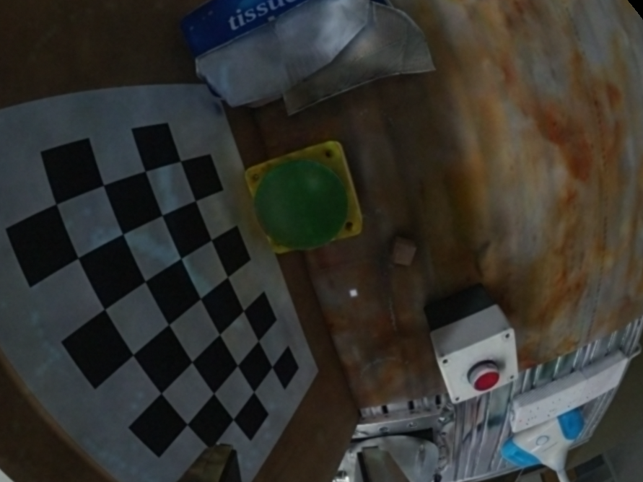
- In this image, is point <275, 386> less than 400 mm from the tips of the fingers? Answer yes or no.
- Yes
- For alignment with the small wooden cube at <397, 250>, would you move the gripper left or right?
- Right
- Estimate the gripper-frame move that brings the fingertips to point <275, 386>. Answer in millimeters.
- Left: 26 mm; down: 48 mm; forward: 156 mm
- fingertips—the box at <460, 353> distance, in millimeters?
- Approx. 191 mm
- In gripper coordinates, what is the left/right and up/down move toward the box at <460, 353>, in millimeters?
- Right: 131 mm; down: 18 mm
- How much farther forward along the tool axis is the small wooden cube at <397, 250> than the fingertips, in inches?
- Approx. 7.2 in
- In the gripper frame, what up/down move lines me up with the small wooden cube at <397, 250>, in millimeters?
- Up: 68 mm
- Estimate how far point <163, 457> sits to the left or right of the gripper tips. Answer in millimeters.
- Left: 84 mm
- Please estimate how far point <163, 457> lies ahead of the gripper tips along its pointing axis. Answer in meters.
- Approx. 0.055 m
